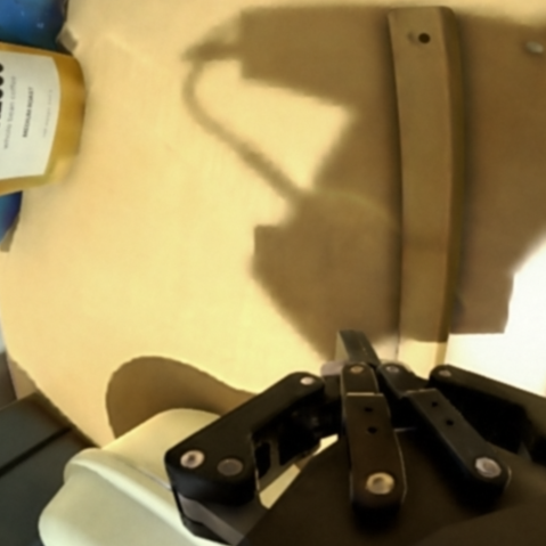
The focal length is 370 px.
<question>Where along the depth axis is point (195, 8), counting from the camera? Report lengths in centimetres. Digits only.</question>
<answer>18.7</answer>
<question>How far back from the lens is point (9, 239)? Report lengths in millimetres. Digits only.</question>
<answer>345</answer>
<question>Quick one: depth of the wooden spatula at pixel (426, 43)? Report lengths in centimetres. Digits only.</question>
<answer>13.6</answer>
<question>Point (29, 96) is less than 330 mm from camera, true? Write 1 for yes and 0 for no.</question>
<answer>1</answer>
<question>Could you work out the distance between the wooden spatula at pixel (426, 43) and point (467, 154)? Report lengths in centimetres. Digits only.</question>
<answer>5.4</answer>
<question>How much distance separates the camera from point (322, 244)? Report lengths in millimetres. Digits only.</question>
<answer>190</answer>
